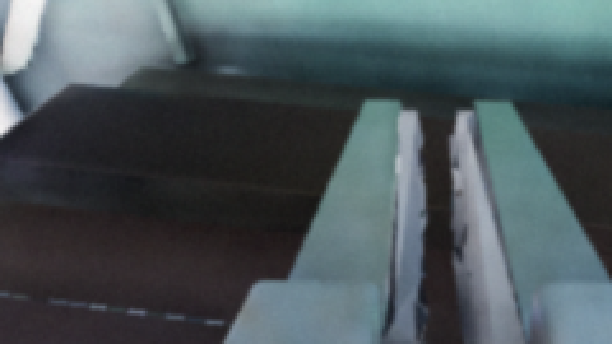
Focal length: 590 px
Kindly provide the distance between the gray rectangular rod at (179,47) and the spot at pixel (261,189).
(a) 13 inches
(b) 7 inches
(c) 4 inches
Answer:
(c)
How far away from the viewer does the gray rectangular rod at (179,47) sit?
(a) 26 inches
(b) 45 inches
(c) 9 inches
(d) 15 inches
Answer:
(c)
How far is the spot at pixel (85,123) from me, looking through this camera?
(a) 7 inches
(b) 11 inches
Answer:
(a)
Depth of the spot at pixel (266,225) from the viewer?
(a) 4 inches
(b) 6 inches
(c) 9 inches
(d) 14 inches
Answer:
(b)
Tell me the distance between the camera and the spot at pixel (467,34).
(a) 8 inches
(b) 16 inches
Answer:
(a)
